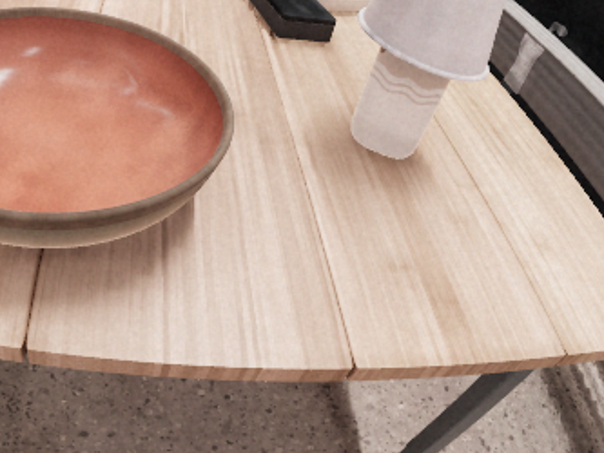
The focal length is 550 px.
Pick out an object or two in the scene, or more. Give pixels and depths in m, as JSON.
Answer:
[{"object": "black flat box", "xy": [294, 6], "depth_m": 0.522}]

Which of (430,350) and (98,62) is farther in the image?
(98,62)

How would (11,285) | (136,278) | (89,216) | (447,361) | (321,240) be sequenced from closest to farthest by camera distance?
(89,216) → (11,285) → (136,278) → (447,361) → (321,240)

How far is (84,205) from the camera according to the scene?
0.276 metres

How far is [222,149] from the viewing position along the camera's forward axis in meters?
0.271

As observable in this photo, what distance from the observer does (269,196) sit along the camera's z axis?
0.344 metres

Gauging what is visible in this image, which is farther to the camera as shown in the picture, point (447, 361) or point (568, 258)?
point (568, 258)

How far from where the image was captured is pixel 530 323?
334 millimetres

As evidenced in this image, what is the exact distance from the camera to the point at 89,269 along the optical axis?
0.858 ft

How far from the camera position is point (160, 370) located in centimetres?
24.4

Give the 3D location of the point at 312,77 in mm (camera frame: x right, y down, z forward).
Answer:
(11, -132, 478)

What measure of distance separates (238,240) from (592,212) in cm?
34.0

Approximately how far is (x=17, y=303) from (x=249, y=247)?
0.425 ft

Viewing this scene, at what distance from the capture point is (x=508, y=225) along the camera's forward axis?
1.328 feet

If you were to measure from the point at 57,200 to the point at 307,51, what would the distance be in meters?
0.318

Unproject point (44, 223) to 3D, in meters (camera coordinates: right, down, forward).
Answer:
(-0.103, 0.001, 0.206)

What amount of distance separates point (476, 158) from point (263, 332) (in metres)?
0.279

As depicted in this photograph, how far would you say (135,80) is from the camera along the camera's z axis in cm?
35.0
